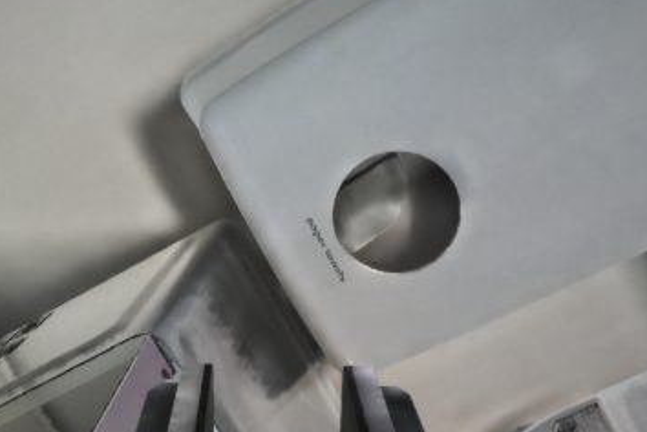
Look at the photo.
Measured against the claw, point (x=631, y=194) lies right.
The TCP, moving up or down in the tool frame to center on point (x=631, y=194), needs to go 2.5 centimetres down.
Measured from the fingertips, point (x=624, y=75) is 40.5 centimetres away.
